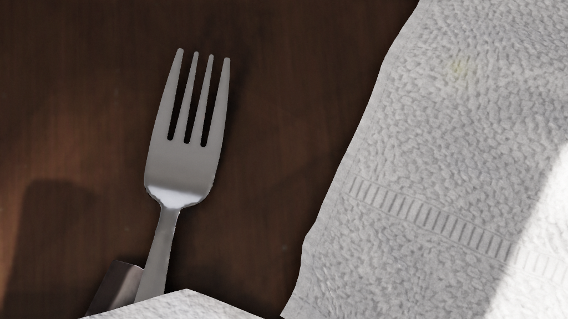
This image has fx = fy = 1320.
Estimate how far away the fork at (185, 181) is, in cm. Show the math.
Real size ≈ 2.7 cm
Edge pixels: (144, 173), (211, 186)
Size in pixels = √((211 − 144)² + (186 − 173)²) = 68 px
Distance = focal length × real size / size in pixels = 1320 × 2.7 / 68 = 52.4 cm
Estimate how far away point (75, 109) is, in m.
0.528
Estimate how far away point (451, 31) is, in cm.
55.1
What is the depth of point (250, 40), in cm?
55.0
